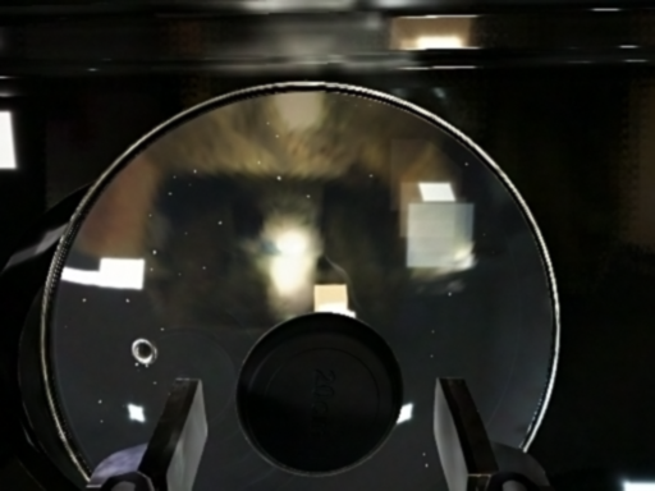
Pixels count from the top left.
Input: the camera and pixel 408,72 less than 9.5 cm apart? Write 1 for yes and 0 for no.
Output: 0
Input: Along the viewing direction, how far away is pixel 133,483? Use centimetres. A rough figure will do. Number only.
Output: 11
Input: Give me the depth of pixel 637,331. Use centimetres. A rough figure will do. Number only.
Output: 25
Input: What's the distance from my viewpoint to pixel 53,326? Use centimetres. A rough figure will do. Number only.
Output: 20
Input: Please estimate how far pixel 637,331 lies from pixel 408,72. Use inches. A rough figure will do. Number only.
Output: 6
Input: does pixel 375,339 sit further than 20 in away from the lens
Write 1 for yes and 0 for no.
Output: 0
